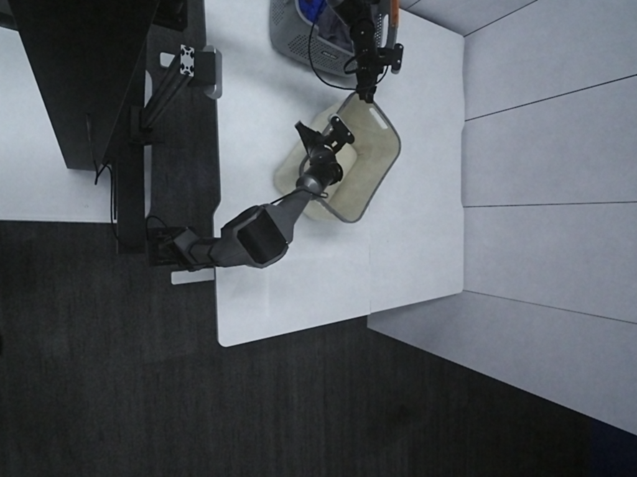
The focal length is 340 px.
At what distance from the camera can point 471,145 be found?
1601 mm

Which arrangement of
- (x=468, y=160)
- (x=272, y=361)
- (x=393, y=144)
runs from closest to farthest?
1. (x=393, y=144)
2. (x=468, y=160)
3. (x=272, y=361)

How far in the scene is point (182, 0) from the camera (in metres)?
0.77

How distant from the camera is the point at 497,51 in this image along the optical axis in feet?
4.79

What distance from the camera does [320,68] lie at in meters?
1.15

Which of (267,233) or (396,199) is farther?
(396,199)

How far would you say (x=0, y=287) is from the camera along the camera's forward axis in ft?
4.30

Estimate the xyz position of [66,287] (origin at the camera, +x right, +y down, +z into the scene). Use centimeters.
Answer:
(-103.9, 20.4, 142.2)

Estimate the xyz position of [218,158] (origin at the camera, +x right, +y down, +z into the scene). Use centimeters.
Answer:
(-29.1, -23.5, 100.4)

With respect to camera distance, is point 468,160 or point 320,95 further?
point 468,160

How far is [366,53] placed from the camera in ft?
2.71

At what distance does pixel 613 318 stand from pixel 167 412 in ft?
6.21

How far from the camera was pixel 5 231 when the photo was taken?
1.31 m

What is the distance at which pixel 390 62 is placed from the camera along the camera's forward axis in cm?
85.5

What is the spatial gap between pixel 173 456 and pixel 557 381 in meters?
1.76

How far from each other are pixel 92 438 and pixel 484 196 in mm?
2033

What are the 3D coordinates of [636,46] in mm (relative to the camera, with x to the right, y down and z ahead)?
(1020, -617, 1104)

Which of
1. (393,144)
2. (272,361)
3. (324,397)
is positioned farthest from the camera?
(324,397)

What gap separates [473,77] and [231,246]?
4.851 ft

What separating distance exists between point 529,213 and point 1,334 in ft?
6.98

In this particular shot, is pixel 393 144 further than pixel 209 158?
No

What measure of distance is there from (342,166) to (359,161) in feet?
0.21

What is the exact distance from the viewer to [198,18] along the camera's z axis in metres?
1.66
